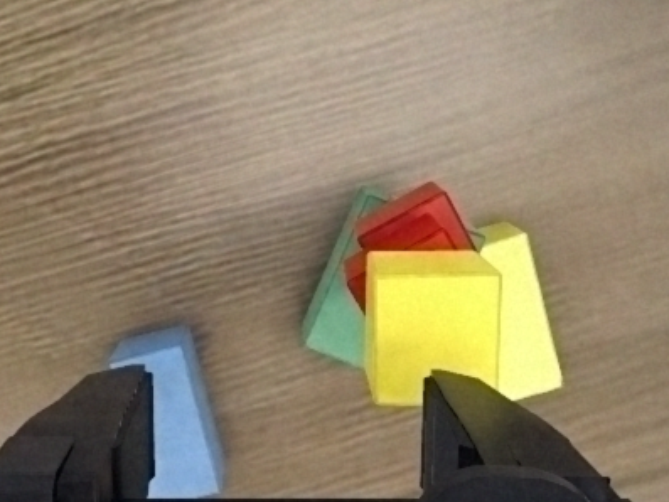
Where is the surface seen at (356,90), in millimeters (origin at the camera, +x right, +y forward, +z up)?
(8, 321, 61)

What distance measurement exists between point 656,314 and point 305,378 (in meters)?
0.141

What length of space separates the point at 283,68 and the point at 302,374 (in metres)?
0.122

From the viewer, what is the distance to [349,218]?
0.321m

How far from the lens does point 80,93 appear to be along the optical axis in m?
0.315

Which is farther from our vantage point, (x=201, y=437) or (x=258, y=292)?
(x=258, y=292)

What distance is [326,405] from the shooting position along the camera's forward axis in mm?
345

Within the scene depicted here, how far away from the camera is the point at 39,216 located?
32.3 centimetres

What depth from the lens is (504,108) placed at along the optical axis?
326mm

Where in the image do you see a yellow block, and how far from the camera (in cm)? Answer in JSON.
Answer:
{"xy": [420, 325], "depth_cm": 18.9}

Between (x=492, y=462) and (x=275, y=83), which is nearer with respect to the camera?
(x=492, y=462)

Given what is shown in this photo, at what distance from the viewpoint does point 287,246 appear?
0.332 m

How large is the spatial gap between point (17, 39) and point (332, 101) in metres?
0.122

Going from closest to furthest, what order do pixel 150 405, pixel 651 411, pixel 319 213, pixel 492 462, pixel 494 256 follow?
pixel 492 462 → pixel 150 405 → pixel 494 256 → pixel 319 213 → pixel 651 411

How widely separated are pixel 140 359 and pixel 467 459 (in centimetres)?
20.1

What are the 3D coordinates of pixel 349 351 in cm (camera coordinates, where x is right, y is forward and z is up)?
(0.5, 31.1, -3.7)

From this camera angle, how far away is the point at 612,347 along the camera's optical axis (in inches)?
13.69

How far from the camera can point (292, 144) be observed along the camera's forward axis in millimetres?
324
